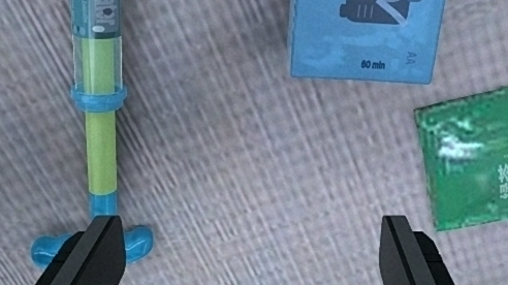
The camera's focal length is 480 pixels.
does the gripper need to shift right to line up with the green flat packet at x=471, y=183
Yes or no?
Yes.
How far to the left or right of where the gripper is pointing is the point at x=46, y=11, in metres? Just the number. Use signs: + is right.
-0.135
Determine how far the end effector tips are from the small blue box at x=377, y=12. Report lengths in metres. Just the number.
0.115
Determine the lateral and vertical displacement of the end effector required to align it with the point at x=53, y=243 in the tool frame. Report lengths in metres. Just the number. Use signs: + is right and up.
[-0.145, -0.103]
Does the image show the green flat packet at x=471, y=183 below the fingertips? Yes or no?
No.
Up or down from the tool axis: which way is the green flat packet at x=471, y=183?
down
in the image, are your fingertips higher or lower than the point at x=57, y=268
Higher.
